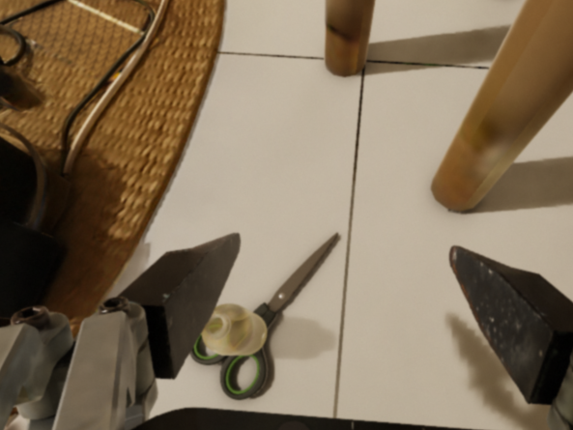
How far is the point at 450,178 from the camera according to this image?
0.954 ft

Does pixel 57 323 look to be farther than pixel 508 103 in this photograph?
No

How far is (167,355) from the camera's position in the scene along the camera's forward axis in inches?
3.04

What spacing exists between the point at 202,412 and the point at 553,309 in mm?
77

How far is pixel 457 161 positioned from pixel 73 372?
0.967 ft

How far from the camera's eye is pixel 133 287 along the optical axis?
0.080 metres

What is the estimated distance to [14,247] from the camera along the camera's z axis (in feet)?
1.052

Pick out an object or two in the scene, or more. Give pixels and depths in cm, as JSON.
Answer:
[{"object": "small yellow bottle", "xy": [226, 332], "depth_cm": 21.6}]

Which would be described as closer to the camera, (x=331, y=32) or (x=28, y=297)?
(x=28, y=297)

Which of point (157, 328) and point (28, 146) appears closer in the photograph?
point (157, 328)

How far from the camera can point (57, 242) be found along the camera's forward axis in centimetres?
35.8

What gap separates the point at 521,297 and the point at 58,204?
0.418 metres

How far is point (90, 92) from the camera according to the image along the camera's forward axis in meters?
0.438

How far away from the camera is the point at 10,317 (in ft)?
1.048

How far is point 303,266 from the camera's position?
32.1 centimetres

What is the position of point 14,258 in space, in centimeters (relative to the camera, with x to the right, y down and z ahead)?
(-24.0, 4.0, 32.1)

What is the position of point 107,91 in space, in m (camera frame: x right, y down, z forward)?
(-0.215, -0.151, 0.434)
